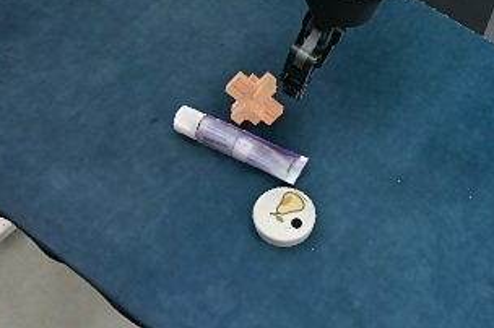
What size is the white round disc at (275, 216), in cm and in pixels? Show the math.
True size ≈ 7.0 cm
Opposite edges: (253, 216), (314, 216)
Size in the image = 314 - 253 = 61 px
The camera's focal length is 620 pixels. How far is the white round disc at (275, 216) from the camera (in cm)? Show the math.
Distance from the camera = focal length × true size / size in the image = 620 × 7.0 / 61 = 71.1 cm
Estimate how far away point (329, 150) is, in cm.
78.1
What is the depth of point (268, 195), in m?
0.722
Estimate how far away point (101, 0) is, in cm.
86.7
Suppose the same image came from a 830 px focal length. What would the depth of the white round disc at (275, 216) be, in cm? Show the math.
Distance from the camera = focal length × true size / size in the image = 830 × 7.0 / 61 = 95.2 cm
